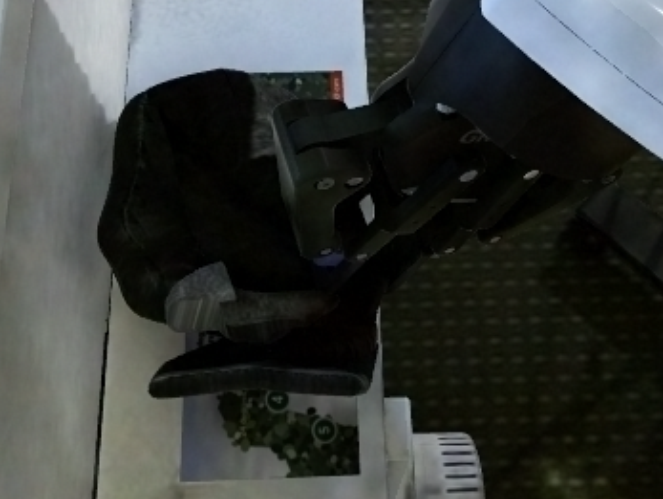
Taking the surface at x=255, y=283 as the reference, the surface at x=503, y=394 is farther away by 65.5 cm.
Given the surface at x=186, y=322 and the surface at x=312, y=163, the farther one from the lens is the surface at x=186, y=322.
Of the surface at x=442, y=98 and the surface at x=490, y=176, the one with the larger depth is the surface at x=490, y=176.
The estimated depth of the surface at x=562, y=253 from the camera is 104.4 cm.
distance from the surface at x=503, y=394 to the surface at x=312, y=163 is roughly 79.8 cm
